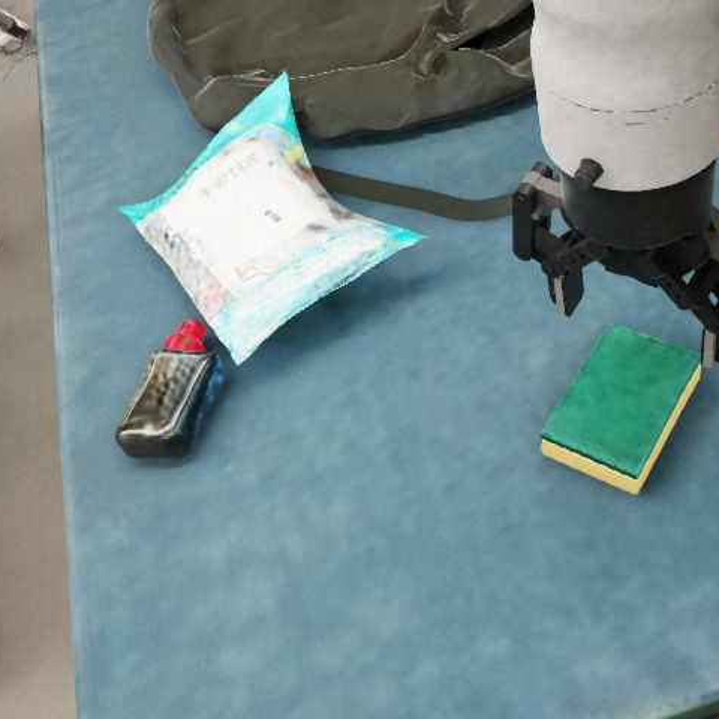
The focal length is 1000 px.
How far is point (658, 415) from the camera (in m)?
0.623
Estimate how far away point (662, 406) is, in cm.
62.6
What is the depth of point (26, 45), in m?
2.380
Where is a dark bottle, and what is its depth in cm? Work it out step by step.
Pixel: (186, 385)
Edges: (145, 459), (195, 350)
Apparent span = √((195 − 145)² + (459 − 350)²) = 120 px
Actual span ≈ 8.1 cm
Distance = focal length × actual span / apparent span = 1000 × 8.1 / 120 = 67.5 cm
